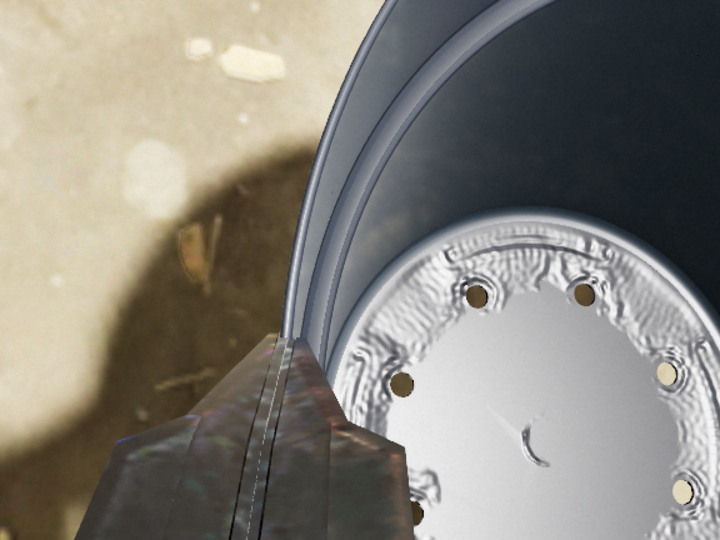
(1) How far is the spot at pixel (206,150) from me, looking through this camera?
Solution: 34.2cm
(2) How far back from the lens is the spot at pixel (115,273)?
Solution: 32.1cm
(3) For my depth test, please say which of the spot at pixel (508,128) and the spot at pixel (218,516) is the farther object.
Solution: the spot at pixel (508,128)
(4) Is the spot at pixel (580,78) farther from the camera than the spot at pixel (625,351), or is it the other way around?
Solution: the spot at pixel (625,351)
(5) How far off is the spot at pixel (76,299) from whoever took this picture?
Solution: 31.5cm
